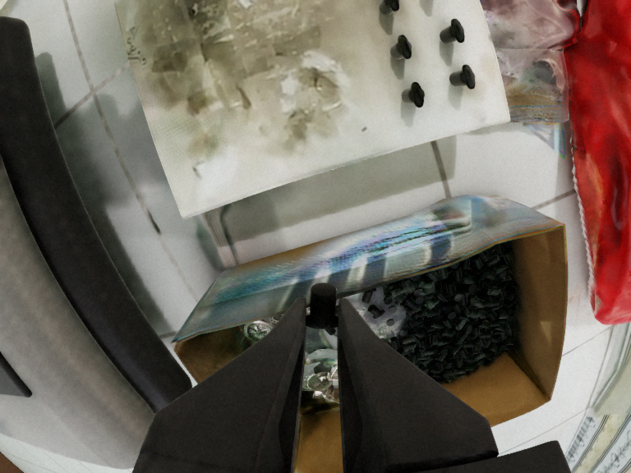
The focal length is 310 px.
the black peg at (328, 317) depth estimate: 108 mm
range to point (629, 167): 172 mm
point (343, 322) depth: 91 mm
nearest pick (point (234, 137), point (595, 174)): point (234, 137)
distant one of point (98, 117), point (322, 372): point (322, 372)
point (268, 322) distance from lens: 353 mm
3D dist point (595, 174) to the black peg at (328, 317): 302 mm
